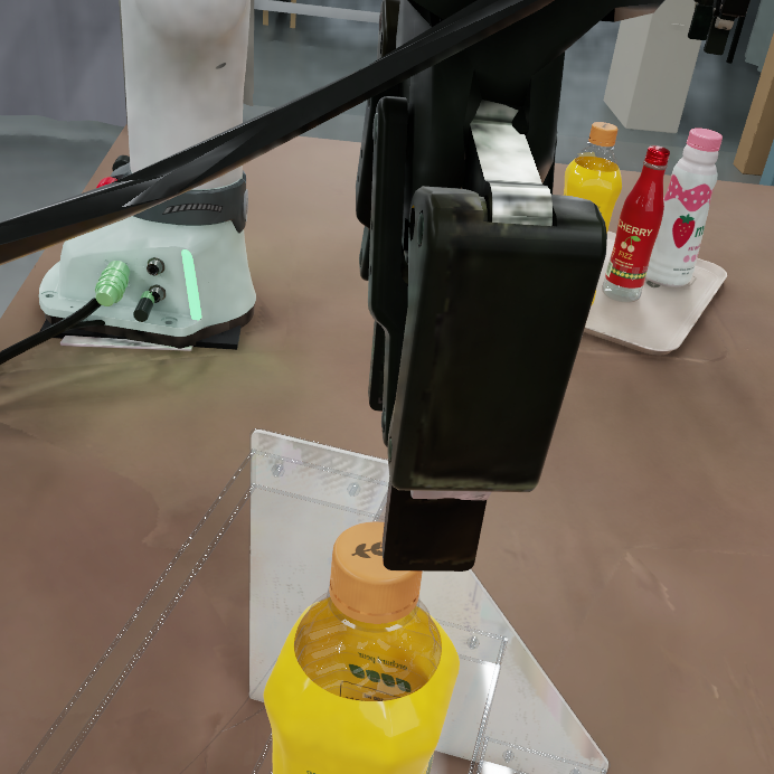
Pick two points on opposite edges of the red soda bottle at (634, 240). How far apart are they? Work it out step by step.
Actual size ≈ 17.0 cm
Endpoints: (619, 301), (654, 165)
Size in the image = √((654 − 619)² + (301 − 165)²) = 140 px
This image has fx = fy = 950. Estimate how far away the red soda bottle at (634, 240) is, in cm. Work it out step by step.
Depth = focal length × actual size ÷ size in the image = 950 × 17.0 ÷ 140 = 115.4 cm
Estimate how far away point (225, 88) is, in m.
0.875
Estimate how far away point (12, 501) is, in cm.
76.0
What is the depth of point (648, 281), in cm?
125.8
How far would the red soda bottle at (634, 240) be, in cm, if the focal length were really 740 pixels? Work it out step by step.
Depth = focal length × actual size ÷ size in the image = 740 × 17.0 ÷ 140 = 89.9 cm
